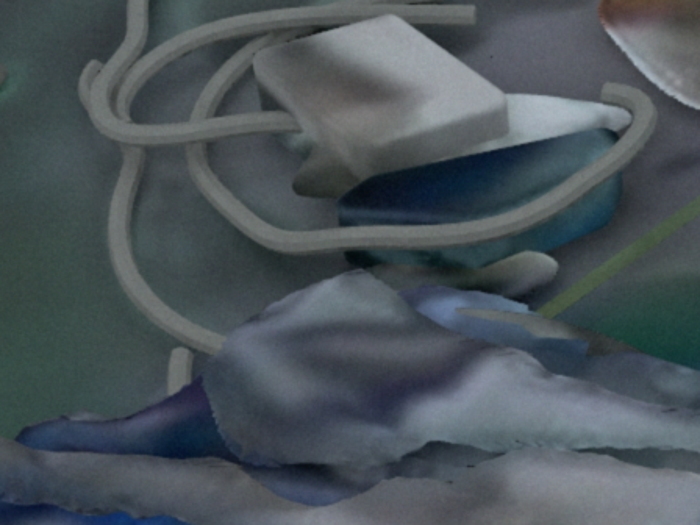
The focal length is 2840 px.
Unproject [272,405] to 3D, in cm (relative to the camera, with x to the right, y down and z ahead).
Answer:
(-1.7, 3.1, 62.4)

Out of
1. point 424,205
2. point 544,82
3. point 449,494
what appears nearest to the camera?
point 449,494

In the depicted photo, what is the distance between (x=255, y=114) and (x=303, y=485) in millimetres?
153

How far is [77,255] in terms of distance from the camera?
750 millimetres

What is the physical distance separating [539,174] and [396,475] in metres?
0.126

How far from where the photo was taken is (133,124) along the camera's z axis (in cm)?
75.5

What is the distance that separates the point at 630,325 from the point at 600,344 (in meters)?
0.074

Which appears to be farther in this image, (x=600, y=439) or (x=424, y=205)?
(x=424, y=205)

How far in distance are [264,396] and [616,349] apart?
81 mm

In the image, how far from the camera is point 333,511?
0.596 metres

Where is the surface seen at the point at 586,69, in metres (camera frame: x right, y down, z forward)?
(0.065, -0.053, 0.775)

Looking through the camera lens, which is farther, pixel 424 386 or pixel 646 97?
pixel 646 97

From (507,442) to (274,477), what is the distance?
0.054 m

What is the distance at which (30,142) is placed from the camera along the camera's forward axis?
778 mm

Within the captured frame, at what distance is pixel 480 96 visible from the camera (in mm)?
733

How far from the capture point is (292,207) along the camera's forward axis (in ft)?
2.471

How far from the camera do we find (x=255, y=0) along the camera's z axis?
80.6 centimetres

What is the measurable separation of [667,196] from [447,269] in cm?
6.3

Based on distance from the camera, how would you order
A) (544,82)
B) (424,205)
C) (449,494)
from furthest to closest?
1. (544,82)
2. (424,205)
3. (449,494)

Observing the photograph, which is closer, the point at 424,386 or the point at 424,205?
the point at 424,386

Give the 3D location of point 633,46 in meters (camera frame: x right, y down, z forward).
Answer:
(0.077, -0.059, 0.771)

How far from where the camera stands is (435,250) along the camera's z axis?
0.723 m

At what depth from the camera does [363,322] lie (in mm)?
638
